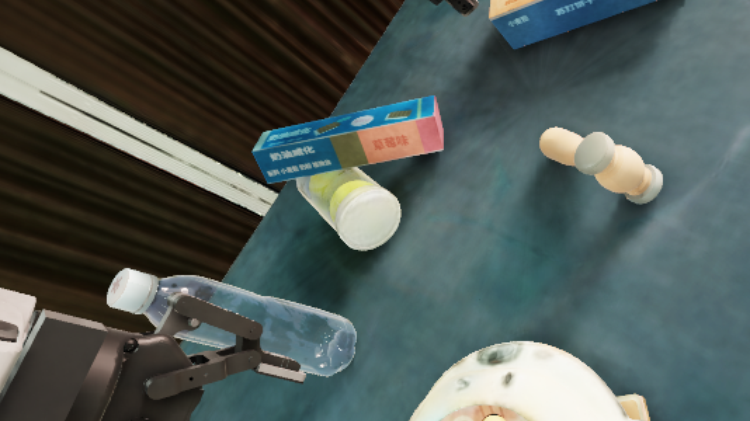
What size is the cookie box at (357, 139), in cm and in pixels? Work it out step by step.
Physical span ≈ 21.5 cm
Endpoints: (257, 161), (440, 122)
Span in the image = √((440 - 257)² + (161 - 122)²) = 187 px
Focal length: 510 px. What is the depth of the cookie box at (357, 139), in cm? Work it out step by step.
Distance = focal length · physical span / span in the image = 510 · 21.5 / 187 = 58.6 cm
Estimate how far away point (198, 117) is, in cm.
90.7
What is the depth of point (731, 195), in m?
0.388
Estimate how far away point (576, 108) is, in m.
0.510
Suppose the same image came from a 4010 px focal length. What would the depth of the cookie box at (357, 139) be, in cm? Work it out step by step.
Distance = focal length · physical span / span in the image = 4010 · 21.5 / 187 = 461.0 cm
